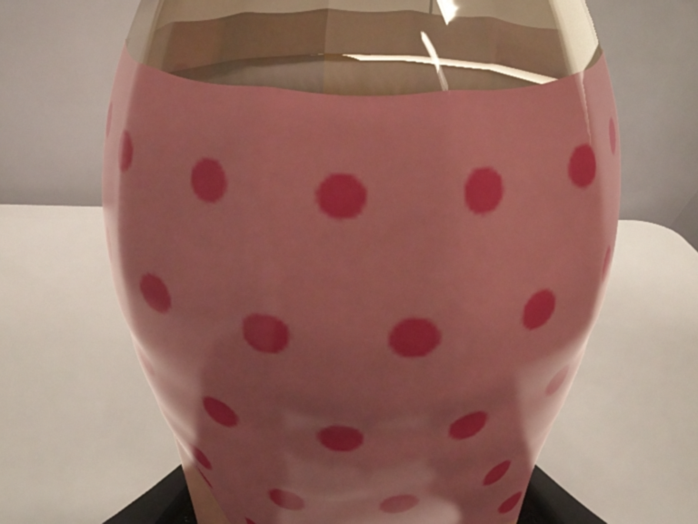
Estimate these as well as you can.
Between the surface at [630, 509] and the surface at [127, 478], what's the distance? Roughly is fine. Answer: 20 cm
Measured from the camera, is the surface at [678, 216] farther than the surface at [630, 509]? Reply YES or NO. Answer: YES
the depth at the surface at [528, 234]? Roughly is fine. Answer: 4 cm
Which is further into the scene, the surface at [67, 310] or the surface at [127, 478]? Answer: the surface at [67, 310]
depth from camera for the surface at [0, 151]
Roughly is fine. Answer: 42 cm
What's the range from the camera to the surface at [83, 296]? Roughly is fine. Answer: 32 cm
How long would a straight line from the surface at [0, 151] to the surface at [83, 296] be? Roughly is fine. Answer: 19 cm
